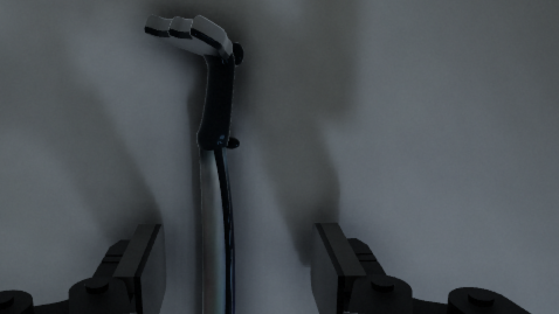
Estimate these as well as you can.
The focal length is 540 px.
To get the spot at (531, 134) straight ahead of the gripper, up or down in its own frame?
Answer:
up
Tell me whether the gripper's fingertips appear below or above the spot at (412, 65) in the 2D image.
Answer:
below
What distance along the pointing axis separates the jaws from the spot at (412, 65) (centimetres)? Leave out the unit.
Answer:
0.7
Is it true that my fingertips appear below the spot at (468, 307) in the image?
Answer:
no
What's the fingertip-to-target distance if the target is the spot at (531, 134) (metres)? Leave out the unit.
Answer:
0.091
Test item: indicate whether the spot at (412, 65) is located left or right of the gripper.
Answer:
right
